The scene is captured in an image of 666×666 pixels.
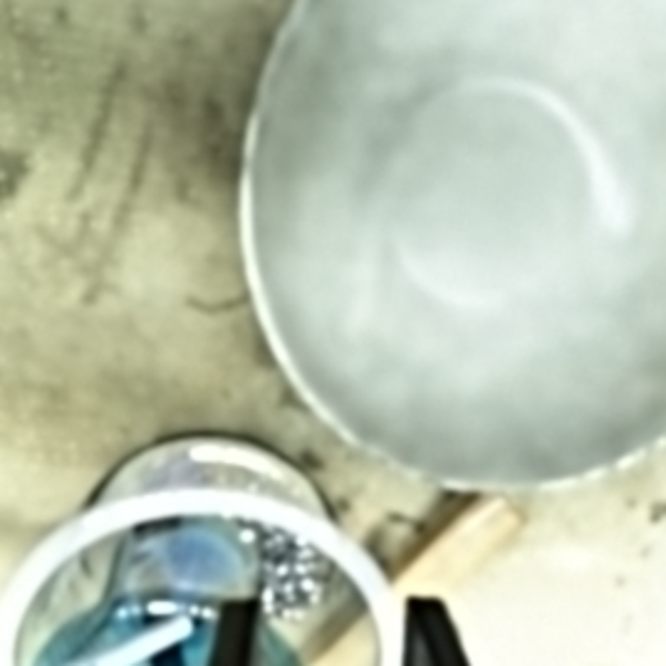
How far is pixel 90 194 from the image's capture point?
183 mm

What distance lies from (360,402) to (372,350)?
0.02 m

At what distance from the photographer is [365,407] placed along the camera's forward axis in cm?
16.9

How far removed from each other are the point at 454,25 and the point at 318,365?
9.3cm

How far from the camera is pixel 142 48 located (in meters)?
0.18

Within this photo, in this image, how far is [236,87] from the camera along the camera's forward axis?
0.18 m

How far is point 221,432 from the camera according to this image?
19.9 centimetres

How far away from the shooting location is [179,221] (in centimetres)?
18.8

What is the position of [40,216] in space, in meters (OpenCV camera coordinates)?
(-0.085, -0.030, 0.182)

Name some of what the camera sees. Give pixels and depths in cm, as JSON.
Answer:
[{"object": "white bowl", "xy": [565, 120], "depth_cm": 19.2}]

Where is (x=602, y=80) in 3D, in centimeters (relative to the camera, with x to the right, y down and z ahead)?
(7.2, -6.4, 18.8)

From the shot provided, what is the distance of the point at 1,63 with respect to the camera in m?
0.17

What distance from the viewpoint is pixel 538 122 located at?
192mm
